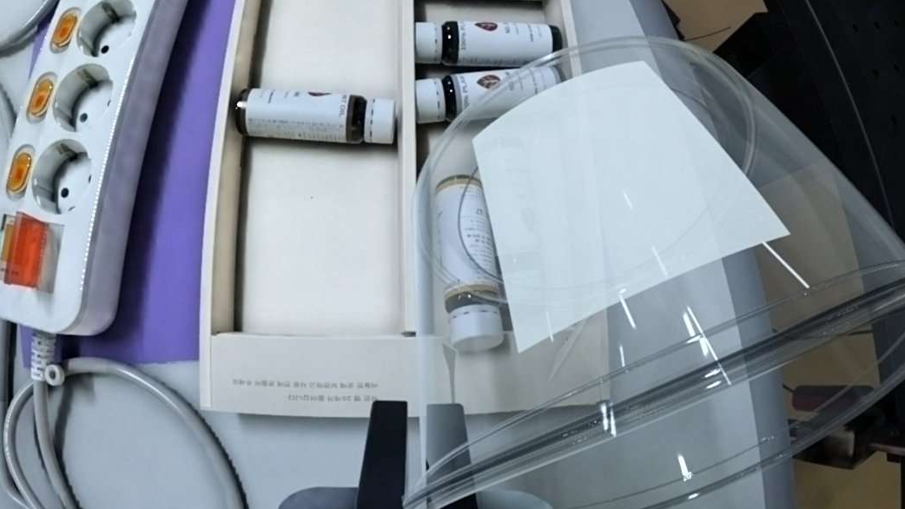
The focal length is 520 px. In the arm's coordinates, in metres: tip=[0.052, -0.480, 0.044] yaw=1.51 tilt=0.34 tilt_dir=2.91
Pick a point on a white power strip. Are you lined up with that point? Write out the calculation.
White power strip: pixel (31, 272)
Spot straight below the gripper: (402, 380)
Gap right in the image ≈ -0.174 m
Gap up in the image ≈ 0.035 m
Image right, in the arm's axes = (cos(yaw), sin(yaw)) = (cos(1.51), sin(1.51)) = (0.061, 0.998)
Image up, in the arm's axes = (-sin(yaw), cos(yaw)) = (-0.998, 0.061)
Move = gap right · image right + gap up · image up = -0.174 · (0.061, 0.998) + 0.035 · (-0.998, 0.061) = (-0.046, -0.172) m
New position = tip + move = (0.052, -0.480) + (-0.046, -0.172) = (0.006, -0.652) m
Length of the move = √((-0.046)² + (-0.172)²) = 0.178 m
Lined up (within 0.02 m)? 0.178 ≥ 0.02, so no
